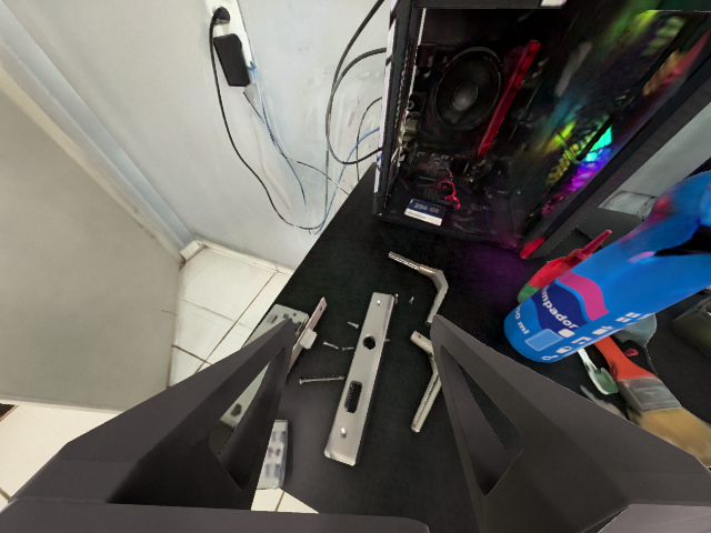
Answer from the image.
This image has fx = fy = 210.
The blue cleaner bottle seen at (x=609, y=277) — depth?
Looks like 16.5 centimetres.
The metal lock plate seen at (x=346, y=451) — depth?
Looks like 19.5 centimetres.
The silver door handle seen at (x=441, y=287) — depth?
Looks like 29.7 centimetres.
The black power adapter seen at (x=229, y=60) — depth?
Looks like 47.0 centimetres.
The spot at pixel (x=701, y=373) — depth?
Looks like 24.6 centimetres.
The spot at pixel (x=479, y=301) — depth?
Looks like 30.4 centimetres.
